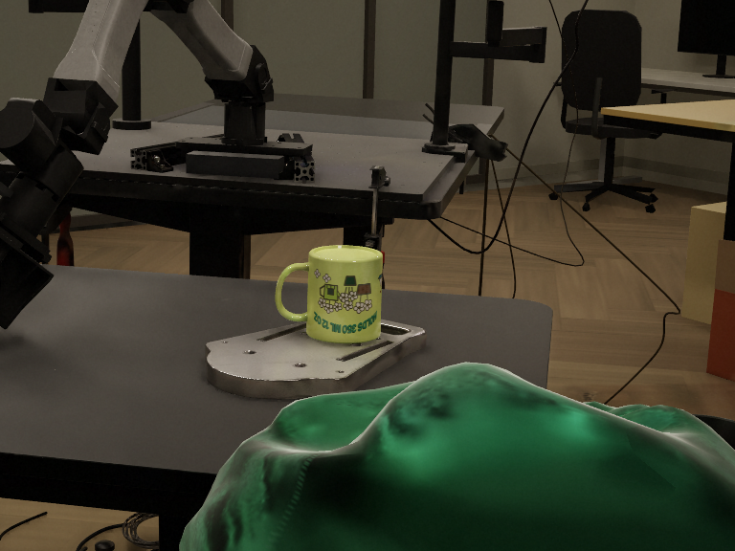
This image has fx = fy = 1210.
(1) depth from camera for the yellow-green mug located at x=333, y=296
Solution: 1.34 m
(2) I need to know: is the silver metal plate located at x=260, y=373 nearer the camera than the spot at x=223, y=275 is? Answer yes or no.
Solution: yes
(3) Quick one: the spot at x=62, y=87 or the spot at x=221, y=240, which is farther out from the camera?
Solution: the spot at x=221, y=240
(4) Camera distance of the spot at x=609, y=528?
Solution: 0.56 m
